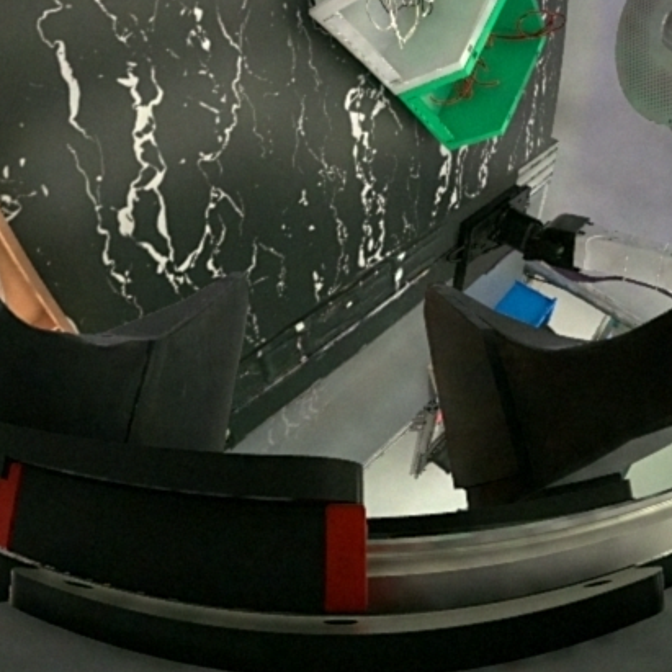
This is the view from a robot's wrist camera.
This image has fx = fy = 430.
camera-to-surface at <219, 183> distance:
29.3 centimetres
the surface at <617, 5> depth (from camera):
46.3 centimetres
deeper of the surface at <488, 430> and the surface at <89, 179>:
The surface at <89, 179>
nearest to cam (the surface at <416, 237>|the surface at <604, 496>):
The surface at <604, 496>
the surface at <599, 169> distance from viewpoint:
69.9 centimetres
